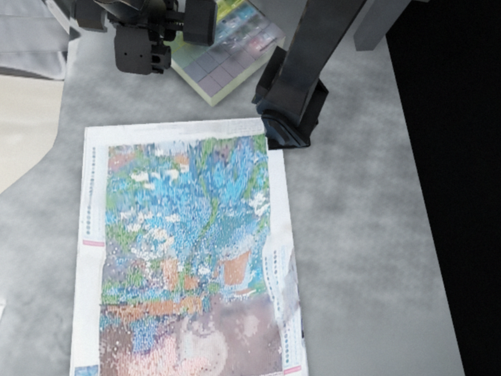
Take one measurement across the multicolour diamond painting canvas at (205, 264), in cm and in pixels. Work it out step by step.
True span ≈ 30.0 cm
Edge pixels: (75, 279), (294, 254)
Span in the image = √((294 - 75)² + (279 - 254)²) = 220 px
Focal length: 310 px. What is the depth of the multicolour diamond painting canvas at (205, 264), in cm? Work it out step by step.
Depth = focal length · true span / span in the image = 310 · 30.0 / 220 = 42.3 cm
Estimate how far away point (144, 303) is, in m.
0.412
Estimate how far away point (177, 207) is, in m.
0.449
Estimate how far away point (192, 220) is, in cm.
44.6
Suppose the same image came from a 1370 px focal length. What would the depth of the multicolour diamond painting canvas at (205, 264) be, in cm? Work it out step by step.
Depth = focal length · true span / span in the image = 1370 · 30.0 / 220 = 186.8 cm
